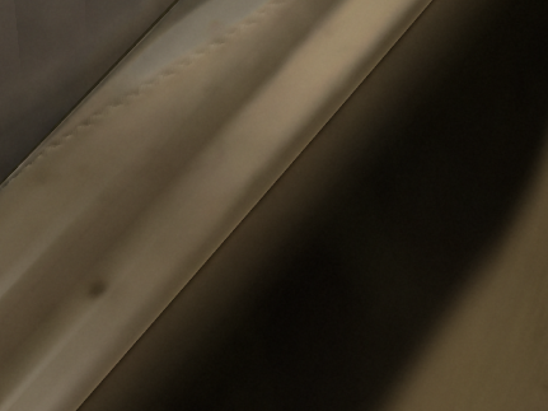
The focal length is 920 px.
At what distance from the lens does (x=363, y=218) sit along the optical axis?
236 mm

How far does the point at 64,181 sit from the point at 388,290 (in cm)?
11.0

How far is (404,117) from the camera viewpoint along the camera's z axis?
0.230 m

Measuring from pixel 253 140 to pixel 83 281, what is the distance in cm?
4.8

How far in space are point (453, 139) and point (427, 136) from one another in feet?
0.053

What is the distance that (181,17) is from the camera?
216 millimetres

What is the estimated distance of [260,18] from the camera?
211mm

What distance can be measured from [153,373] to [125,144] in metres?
0.050

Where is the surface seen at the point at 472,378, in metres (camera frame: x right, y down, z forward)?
(0.079, 0.069, 0.362)

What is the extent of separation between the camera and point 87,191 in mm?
196

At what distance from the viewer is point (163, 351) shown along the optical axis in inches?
7.63

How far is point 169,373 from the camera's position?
199 millimetres

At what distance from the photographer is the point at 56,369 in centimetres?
18.6

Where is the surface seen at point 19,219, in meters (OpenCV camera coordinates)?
(-0.054, 0.003, 0.196)

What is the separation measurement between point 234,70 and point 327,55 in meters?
0.022

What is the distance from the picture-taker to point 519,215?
0.329m

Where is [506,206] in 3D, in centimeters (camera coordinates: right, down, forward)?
(7.9, 0.1, 31.5)
